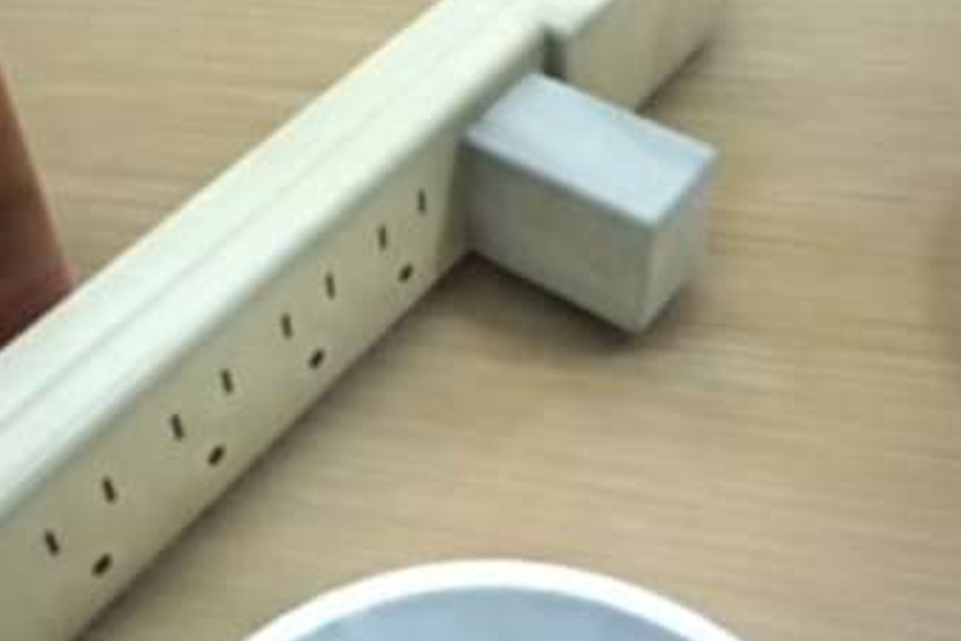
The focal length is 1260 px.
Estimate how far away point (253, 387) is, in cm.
23.8
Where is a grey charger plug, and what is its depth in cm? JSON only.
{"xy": [627, 225], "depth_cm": 24.3}
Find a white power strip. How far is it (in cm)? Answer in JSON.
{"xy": [378, 185], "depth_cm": 24.4}
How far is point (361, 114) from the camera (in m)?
0.253
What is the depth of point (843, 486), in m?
0.243
